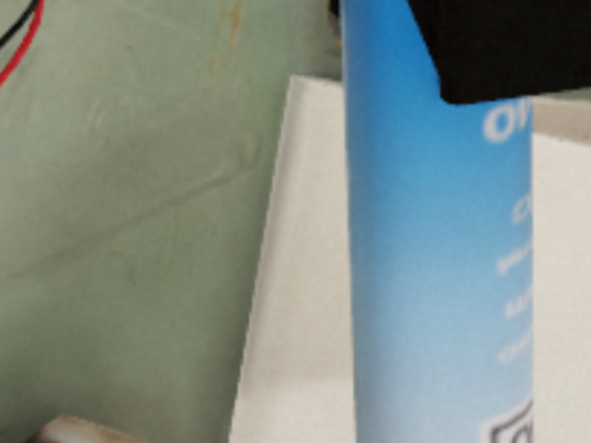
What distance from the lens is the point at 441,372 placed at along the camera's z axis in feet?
0.696

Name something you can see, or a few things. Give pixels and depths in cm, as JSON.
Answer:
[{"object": "solder wire tube", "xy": [424, 322], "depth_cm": 21.0}]

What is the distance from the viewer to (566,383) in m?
0.619

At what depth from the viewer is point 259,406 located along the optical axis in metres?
0.686

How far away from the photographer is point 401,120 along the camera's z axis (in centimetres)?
20.1

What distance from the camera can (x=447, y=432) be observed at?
21.5 centimetres
